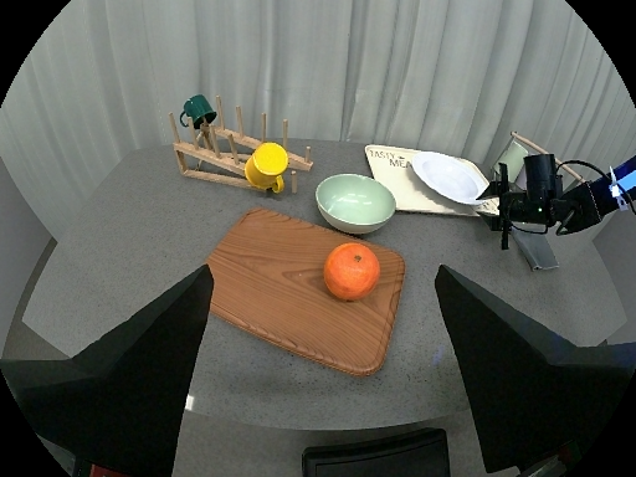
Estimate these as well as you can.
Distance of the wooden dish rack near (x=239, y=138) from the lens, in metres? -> 0.529 m
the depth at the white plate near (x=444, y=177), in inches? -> 22.4 in
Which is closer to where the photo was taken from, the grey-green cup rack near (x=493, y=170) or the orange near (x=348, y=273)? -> the orange
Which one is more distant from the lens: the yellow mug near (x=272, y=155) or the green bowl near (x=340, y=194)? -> the green bowl
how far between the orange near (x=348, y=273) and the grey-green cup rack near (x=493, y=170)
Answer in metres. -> 0.695 m
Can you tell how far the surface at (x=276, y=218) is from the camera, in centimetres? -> 42.4 cm
